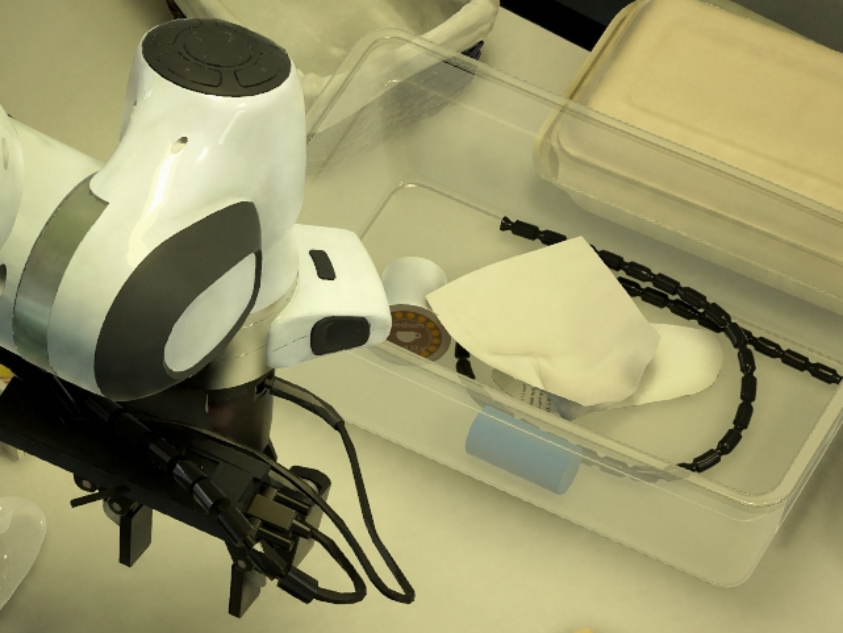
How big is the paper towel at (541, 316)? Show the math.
Real size ≈ 10.9 cm
Endpoints: (498, 261), (609, 405)
Apparent size = √((609 − 498)² + (405 − 261)²) = 182 px
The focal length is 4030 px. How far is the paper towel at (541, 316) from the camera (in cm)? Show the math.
Depth = focal length × real size / apparent size = 4030 × 10.9 / 182 = 241.4 cm
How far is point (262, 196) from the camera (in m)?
1.844
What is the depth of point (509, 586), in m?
2.205
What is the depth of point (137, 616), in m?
2.196
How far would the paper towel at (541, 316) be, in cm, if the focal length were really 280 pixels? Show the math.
Depth = focal length × real size / apparent size = 280 × 10.9 / 182 = 16.8 cm
